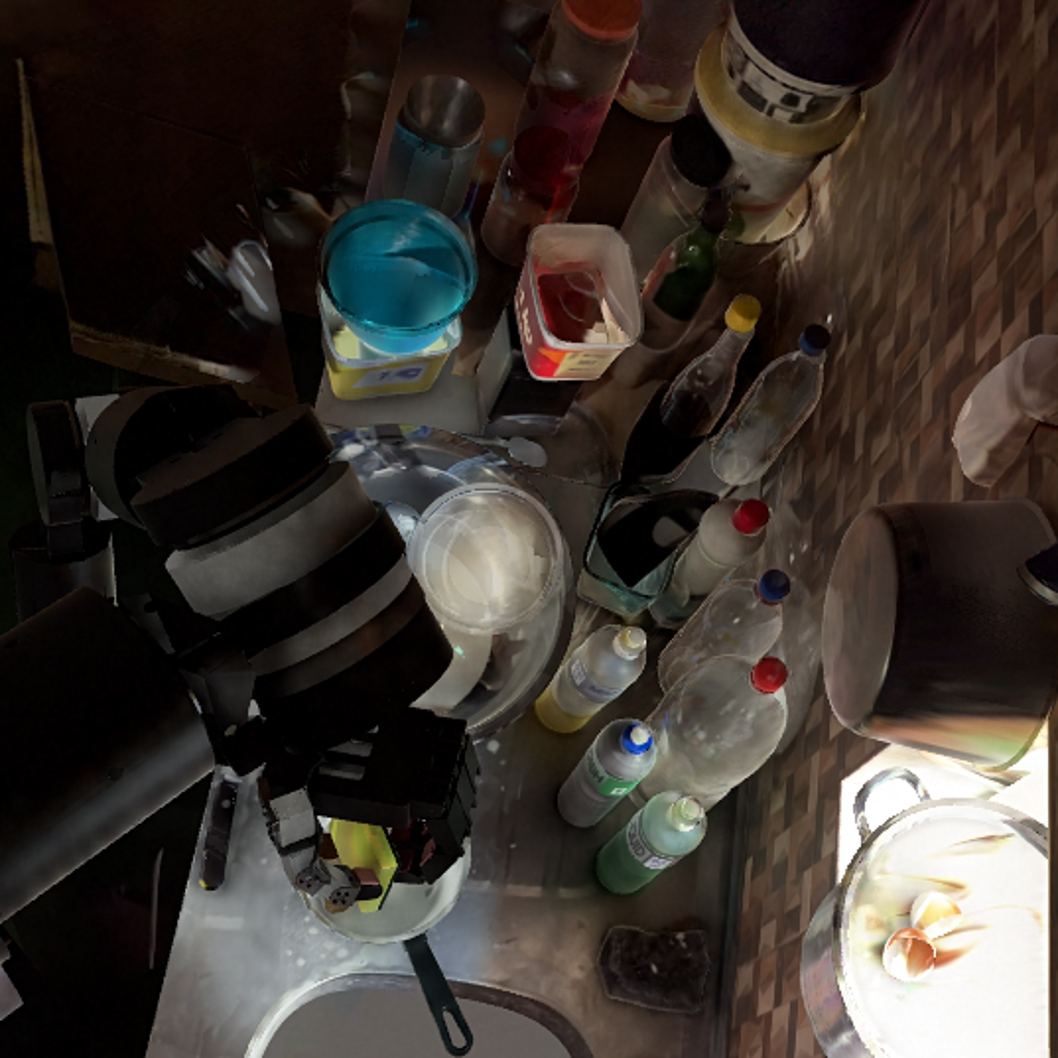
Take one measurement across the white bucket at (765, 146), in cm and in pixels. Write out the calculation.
True size ≈ 16.3 cm
Opposite edges: (686, 108), (811, 174)
Apparent size = √((811 - 686)² + (174 - 108)²) = 141 px
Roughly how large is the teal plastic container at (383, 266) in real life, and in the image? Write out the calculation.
True size ≈ 16.2 cm
Opposite edges: (364, 203), (435, 340)
Apparent size = √((435 - 364)² + (340 - 203)²) = 154 px
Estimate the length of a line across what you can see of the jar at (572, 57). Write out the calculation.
True size ≈ 10.1 cm
Opposite edges: (540, 46), (622, 74)
Apparent size = √((622 - 540)² + (74 - 46)²) = 87 px
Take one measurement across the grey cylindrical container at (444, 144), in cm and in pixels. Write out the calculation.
True size ≈ 9.8 cm
Opposite edges: (394, 129), (478, 155)
Apparent size = √((478 - 394)² + (155 - 129)²) = 88 px
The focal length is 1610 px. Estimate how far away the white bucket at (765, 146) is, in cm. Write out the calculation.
Depth = focal length × true size / apparent size = 1610 × 16.3 / 141 = 186.1 cm
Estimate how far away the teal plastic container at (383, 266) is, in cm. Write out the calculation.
Depth = focal length × true size / apparent size = 1610 × 16.2 / 154 = 169.4 cm
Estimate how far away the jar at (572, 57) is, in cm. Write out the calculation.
Depth = focal length × true size / apparent size = 1610 × 10.1 / 87 = 186.9 cm
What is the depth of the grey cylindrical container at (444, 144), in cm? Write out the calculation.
Depth = focal length × true size / apparent size = 1610 × 9.8 / 88 = 179.3 cm
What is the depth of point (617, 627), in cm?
155.9
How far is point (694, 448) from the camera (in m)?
1.790
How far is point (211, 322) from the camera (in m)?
2.273
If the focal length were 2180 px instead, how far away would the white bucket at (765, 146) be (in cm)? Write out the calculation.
Depth = focal length × true size / apparent size = 2180 × 16.3 / 141 = 252.0 cm
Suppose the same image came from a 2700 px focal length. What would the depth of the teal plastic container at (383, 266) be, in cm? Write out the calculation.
Depth = focal length × true size / apparent size = 2700 × 16.2 / 154 = 284.0 cm
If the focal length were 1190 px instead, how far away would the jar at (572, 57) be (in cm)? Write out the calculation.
Depth = focal length × true size / apparent size = 1190 × 10.1 / 87 = 138.1 cm
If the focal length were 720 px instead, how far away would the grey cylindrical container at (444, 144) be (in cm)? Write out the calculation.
Depth = focal length × true size / apparent size = 720 × 9.8 / 88 = 80.2 cm
